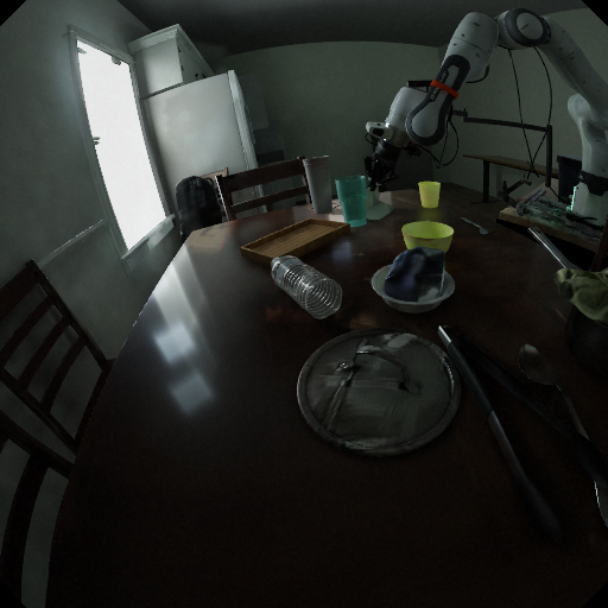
Report the point-to-point distance between the pot lid @ (384,405) and the teal cup @ (354,198). Report lengths in cm. Use a full sentence. Answer: Taking depth into account, the pot lid @ (384,405) and the teal cup @ (354,198) are 60.2 cm apart.
Based on this photo, what's the distance between the chair @ (29,282) and the black utensils @ (574,438) (cm)? Use a full sentence. Answer: A straight line from the chair @ (29,282) to the black utensils @ (574,438) would be 129.2 cm long.
In the real world, how wide is the teal cup @ (354,198) (cm)? Use a full sentence. Answer: Width-wise, the teal cup @ (354,198) comes in at 7.0 cm.
I'm trying to tell which is farther from the camera, the chair @ (29,282) or the pot lid @ (384,405). Use a full sentence. Answer: Of the two, the chair @ (29,282) and the pot lid @ (384,405), the farther is the chair.
